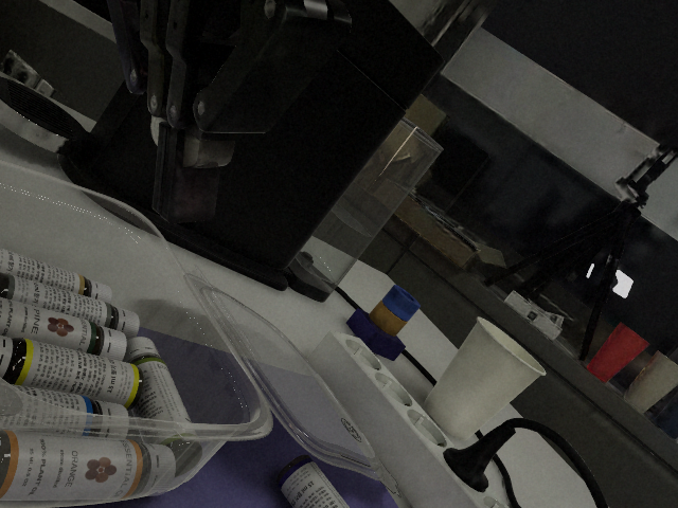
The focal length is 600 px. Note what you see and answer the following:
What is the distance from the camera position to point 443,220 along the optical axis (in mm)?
1679

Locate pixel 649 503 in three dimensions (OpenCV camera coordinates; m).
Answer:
(0.744, 0.597, 1.453)

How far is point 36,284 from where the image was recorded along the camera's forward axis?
30.0 centimetres

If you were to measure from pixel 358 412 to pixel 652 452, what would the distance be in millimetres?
1277

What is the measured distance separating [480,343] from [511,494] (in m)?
0.14

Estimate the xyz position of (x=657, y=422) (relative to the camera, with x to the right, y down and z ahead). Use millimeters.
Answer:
(776, 412, 1482)

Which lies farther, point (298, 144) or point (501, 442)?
point (298, 144)

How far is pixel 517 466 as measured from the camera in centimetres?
68.2

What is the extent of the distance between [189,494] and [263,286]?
0.35 m

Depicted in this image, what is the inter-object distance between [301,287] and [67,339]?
0.40 m

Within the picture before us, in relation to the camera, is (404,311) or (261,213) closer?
(261,213)

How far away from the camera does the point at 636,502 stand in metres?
1.46

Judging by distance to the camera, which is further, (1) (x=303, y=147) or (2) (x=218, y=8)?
(1) (x=303, y=147)

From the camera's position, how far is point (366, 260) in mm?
1713

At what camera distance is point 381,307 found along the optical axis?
2.267ft

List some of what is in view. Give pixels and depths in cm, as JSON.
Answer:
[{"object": "flat carton", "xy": [444, 237], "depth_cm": 164.1}, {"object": "tripod", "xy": [625, 218], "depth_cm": 161.9}]

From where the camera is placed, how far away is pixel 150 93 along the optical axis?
0.23 m

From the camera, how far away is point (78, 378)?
26.7 cm
